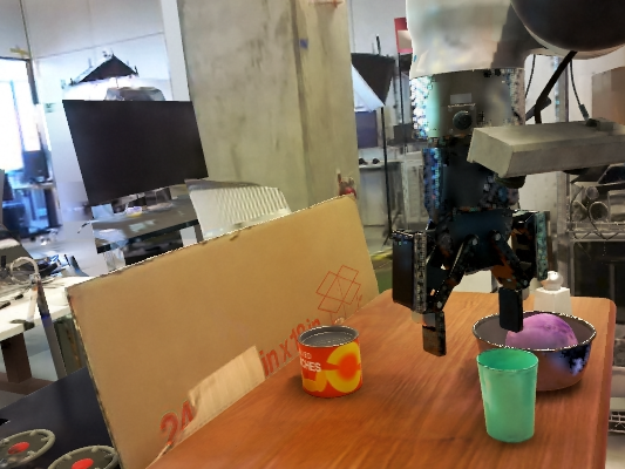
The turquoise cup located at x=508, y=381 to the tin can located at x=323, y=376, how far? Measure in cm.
around 19.6 cm
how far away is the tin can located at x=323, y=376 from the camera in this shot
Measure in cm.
around 58.7 cm
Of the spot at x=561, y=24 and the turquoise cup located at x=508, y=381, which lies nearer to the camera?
the spot at x=561, y=24
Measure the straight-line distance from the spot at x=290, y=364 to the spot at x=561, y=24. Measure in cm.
around 48.9 cm
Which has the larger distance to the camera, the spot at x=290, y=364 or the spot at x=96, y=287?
the spot at x=290, y=364
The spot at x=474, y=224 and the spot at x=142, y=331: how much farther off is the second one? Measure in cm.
around 9.2 cm
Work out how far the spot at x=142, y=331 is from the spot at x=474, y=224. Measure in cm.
around 32.1 cm
